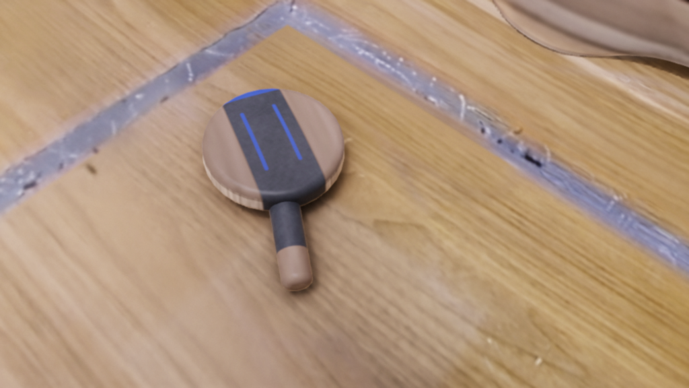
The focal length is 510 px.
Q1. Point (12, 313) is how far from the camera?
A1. 214 millimetres.

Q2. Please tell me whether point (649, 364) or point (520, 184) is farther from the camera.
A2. Point (520, 184).

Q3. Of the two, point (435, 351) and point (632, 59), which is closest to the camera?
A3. Point (435, 351).

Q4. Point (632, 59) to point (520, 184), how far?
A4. 142 millimetres.

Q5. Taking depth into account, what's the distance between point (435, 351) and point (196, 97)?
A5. 186 millimetres.

